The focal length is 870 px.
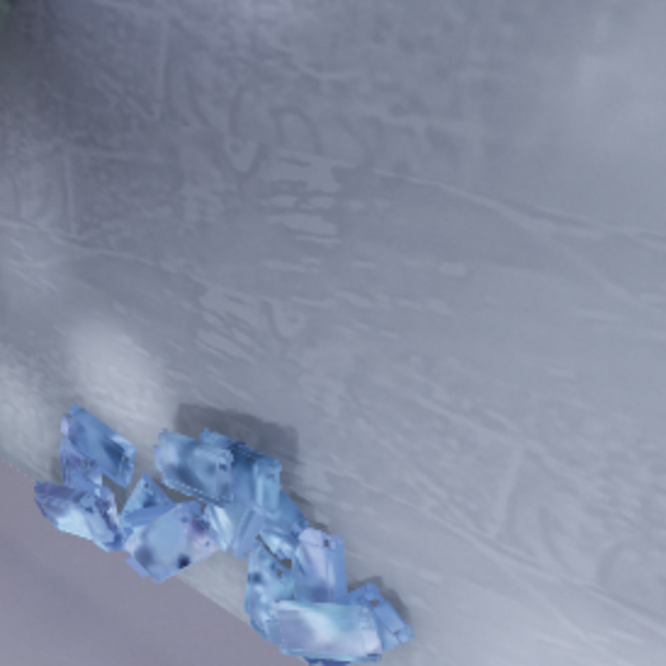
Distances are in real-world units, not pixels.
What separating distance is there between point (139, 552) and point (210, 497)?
0.081 m

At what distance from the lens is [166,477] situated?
407 millimetres

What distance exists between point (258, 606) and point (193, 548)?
0.136 feet

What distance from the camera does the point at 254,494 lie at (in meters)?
0.382

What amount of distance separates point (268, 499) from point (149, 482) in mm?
105

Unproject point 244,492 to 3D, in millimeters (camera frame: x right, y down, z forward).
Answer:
(-40, 69, 386)

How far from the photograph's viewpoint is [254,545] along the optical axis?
1.395 ft

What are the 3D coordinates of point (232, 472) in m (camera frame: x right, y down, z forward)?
(-0.045, 0.061, 0.385)

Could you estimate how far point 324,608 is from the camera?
398 millimetres

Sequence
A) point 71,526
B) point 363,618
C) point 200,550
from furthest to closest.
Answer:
point 71,526 → point 200,550 → point 363,618

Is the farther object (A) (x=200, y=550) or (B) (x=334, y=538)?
(A) (x=200, y=550)

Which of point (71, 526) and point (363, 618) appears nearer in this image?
point (363, 618)

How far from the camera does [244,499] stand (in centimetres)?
38.8

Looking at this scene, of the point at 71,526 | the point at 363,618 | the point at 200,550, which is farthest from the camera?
the point at 71,526

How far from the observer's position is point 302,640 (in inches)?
15.87

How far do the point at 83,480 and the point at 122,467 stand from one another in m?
0.021

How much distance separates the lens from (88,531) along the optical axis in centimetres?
45.4

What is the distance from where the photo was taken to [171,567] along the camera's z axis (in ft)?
1.464

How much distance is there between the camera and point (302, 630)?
0.401 meters

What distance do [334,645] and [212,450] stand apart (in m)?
0.099

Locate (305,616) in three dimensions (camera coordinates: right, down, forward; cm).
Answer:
(-1.4, 12.4, 39.8)

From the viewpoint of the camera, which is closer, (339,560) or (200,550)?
(339,560)

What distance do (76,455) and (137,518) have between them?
0.154ft
